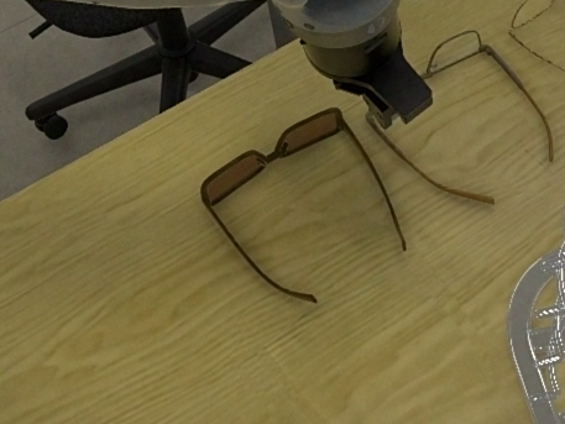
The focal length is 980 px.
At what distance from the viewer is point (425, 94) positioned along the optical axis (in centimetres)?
63.3

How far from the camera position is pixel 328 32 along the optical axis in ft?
1.847

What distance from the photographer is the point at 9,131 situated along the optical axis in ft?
6.325

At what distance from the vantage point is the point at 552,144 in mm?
823

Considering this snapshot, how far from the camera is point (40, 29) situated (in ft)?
4.967

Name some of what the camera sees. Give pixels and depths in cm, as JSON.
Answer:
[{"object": "brown slim frame glasses", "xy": [441, 57], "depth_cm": 88.7}, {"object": "brown plastic frame glasses", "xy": [235, 171], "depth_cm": 83.5}]

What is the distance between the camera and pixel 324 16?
55.4 centimetres

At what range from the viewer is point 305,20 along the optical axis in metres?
0.554

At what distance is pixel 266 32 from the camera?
199.0 centimetres
